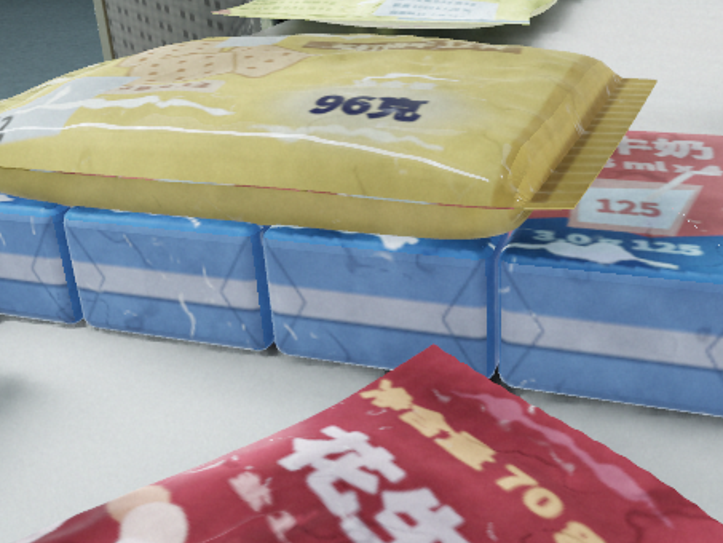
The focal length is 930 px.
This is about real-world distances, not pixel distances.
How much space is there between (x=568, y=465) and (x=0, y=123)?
5.79 inches

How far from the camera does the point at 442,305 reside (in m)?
0.183

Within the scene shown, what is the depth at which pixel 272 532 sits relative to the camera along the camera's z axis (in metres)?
0.119

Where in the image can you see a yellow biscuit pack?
(532, 104)

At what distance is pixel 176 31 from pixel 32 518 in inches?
31.84

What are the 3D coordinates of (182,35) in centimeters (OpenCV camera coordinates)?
(-17.5, -23.0, 90.1)

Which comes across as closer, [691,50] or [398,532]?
[398,532]

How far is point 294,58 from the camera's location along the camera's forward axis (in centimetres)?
22.7

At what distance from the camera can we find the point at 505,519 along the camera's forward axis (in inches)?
4.95

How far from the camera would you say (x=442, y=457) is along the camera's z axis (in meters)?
0.140

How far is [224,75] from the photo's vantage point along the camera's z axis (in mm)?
216

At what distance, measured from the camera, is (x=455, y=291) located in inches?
7.10

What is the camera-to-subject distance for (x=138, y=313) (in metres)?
0.213

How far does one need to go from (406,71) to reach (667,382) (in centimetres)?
9.4

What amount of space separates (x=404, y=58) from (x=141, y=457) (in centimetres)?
11.2

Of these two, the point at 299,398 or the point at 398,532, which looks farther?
the point at 299,398

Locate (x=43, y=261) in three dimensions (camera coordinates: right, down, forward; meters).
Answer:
(-0.073, -0.003, 0.216)

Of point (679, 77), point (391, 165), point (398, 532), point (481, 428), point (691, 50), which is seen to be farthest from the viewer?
point (691, 50)
